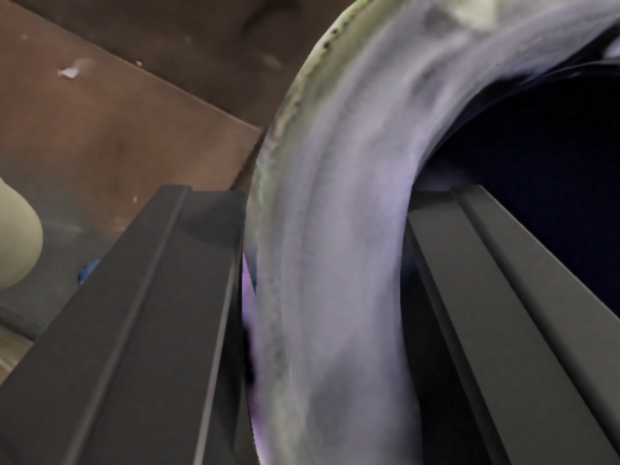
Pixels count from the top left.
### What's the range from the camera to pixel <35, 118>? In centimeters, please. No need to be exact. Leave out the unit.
51

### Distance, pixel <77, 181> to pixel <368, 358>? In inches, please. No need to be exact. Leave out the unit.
19

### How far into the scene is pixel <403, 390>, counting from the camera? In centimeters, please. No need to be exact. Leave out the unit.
8

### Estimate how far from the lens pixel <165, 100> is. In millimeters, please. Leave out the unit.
522

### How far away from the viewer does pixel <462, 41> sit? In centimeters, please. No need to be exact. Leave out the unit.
8

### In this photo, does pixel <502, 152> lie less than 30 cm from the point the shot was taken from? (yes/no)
yes

